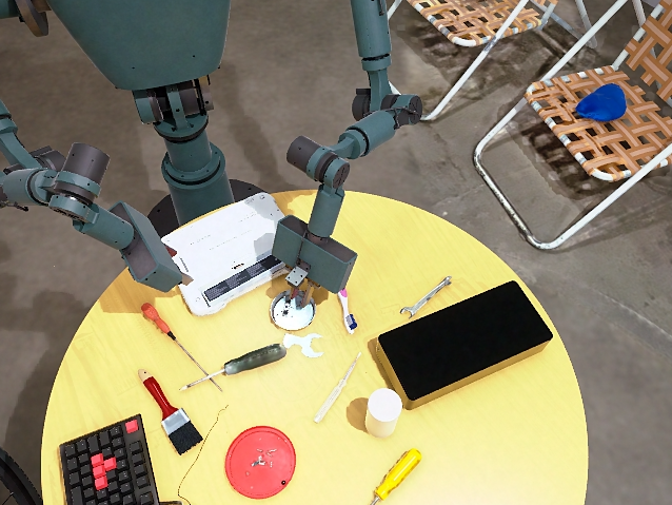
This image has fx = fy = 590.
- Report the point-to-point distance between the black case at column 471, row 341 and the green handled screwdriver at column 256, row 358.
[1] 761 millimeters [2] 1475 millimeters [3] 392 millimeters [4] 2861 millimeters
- [3]
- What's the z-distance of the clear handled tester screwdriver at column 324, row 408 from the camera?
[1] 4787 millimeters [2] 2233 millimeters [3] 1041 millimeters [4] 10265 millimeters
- [3]
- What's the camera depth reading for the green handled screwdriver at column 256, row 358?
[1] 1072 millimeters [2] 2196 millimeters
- [1]
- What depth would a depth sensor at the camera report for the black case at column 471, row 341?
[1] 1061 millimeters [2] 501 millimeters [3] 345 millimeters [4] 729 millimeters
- [1]
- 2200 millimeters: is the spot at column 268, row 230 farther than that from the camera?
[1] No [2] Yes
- [1]
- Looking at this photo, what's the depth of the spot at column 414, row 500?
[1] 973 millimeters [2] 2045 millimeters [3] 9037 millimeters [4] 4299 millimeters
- [1]
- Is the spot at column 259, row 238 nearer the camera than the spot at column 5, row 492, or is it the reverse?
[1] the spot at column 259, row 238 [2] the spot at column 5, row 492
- [1]
